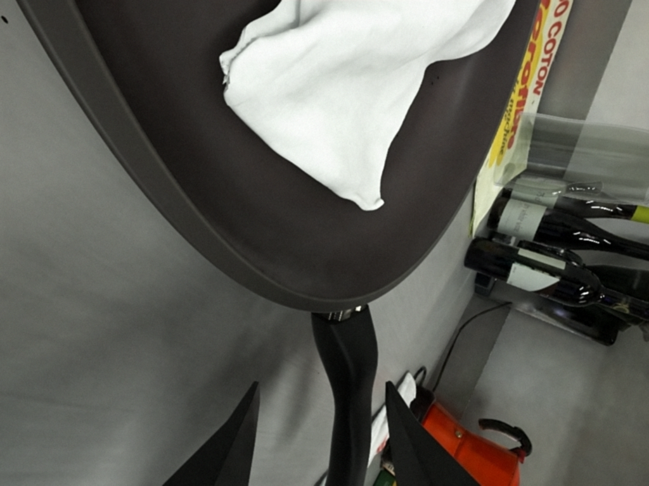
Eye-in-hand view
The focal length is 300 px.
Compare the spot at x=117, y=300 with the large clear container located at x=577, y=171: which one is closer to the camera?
the spot at x=117, y=300
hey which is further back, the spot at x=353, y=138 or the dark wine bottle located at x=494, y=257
the dark wine bottle located at x=494, y=257
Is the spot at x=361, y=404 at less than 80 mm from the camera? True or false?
false
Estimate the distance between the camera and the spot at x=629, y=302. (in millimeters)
about 497 mm
